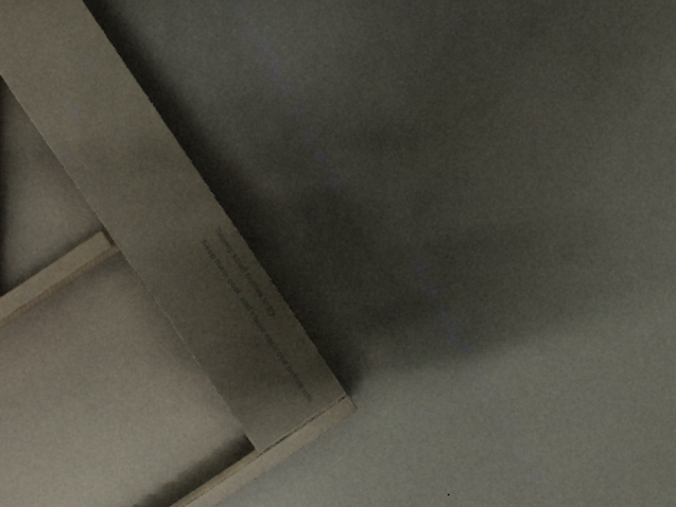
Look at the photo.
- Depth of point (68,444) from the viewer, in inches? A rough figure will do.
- Looks like 11 in.
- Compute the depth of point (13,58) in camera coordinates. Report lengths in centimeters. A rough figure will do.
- Estimated at 25 cm.
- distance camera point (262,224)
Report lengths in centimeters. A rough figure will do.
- Point (262,224) sits about 29 cm away.
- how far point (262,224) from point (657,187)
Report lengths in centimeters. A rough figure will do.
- Somewhere around 14 cm.
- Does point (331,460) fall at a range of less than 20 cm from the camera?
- nope
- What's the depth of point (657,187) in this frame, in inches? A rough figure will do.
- About 12 in from the camera.
